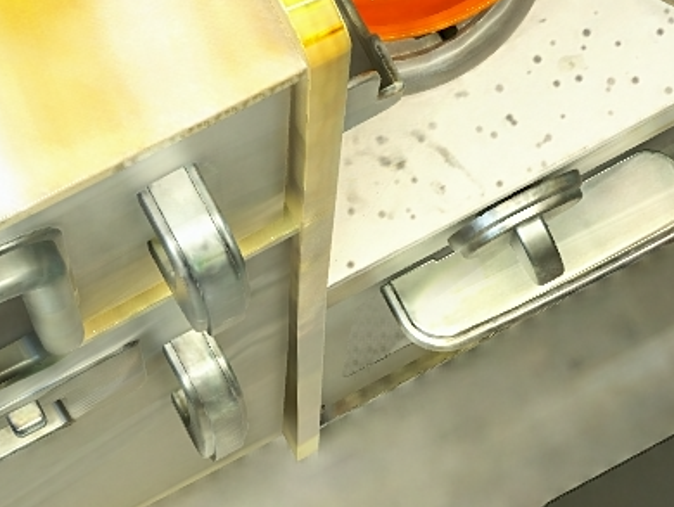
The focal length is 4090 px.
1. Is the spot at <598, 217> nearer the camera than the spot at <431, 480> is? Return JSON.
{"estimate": true}
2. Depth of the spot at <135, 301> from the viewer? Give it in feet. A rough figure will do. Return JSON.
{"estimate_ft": 4}
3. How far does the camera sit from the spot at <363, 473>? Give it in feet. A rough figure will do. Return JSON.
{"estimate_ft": 7}
